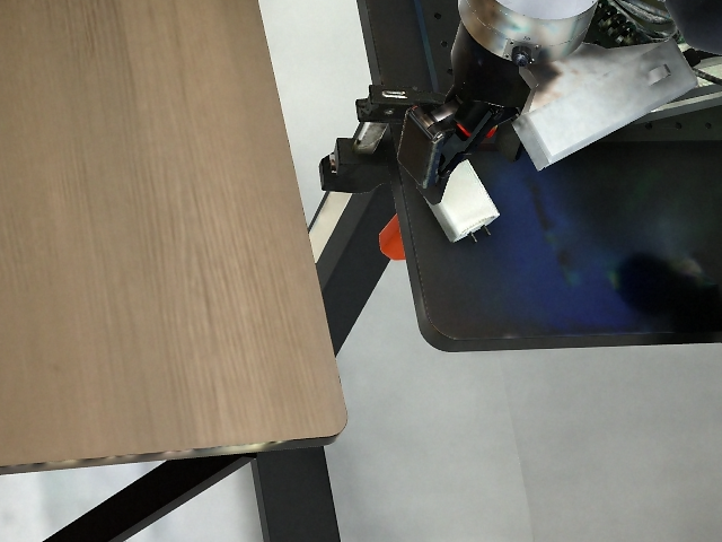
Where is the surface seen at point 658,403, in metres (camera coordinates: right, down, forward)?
(0.317, 0.141, 2.619)

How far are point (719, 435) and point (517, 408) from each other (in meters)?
0.225

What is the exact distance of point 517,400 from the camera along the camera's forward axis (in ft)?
8.455

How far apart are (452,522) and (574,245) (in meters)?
0.728

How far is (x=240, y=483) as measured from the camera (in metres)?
2.452

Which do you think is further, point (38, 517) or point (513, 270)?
point (38, 517)

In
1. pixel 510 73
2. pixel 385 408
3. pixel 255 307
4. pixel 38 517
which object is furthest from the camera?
pixel 385 408

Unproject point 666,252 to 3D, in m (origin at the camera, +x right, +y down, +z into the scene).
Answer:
(0.228, -0.014, 1.838)

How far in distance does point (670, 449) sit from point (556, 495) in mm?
145

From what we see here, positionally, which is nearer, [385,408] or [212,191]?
[212,191]

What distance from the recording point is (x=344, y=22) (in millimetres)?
2752

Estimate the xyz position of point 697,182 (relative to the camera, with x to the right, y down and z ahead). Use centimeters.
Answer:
(25.7, -6.8, 187.7)

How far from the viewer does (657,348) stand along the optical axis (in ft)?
8.699

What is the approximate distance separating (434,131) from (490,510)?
3.043 ft

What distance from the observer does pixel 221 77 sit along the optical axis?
181.8cm

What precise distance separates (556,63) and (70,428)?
406 mm

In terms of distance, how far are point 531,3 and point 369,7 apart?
33.7 cm

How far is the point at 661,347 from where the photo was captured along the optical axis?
2.653m

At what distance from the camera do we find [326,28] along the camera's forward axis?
2.742 meters

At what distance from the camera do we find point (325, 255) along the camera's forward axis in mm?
2247

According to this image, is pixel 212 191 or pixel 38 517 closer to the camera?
pixel 212 191

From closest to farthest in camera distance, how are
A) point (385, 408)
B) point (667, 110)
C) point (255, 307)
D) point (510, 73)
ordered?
point (510, 73) → point (255, 307) → point (667, 110) → point (385, 408)

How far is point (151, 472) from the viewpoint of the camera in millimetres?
1768
